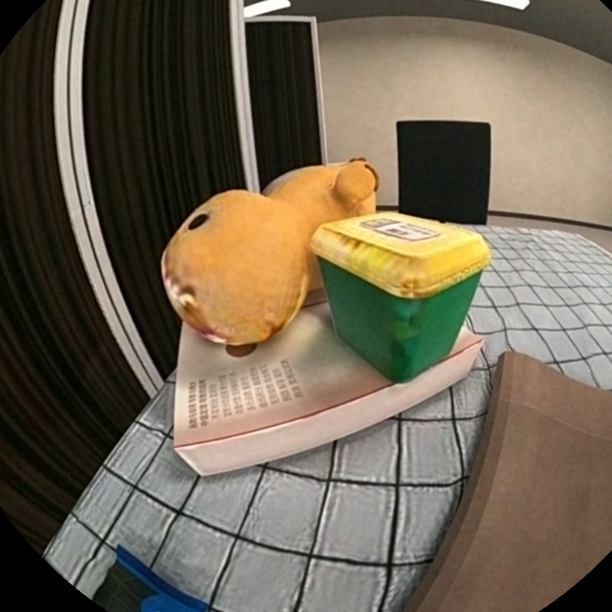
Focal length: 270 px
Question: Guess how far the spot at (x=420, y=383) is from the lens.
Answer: 15.2 centimetres

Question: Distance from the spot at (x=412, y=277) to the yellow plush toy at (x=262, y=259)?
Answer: 7.5 centimetres

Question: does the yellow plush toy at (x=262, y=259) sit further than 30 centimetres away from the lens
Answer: no

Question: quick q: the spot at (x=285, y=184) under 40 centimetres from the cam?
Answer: yes

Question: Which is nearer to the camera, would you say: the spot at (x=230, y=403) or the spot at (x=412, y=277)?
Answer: the spot at (x=412, y=277)

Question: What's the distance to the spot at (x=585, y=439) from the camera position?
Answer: 9.3 centimetres

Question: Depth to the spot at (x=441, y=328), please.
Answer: 12.4 centimetres

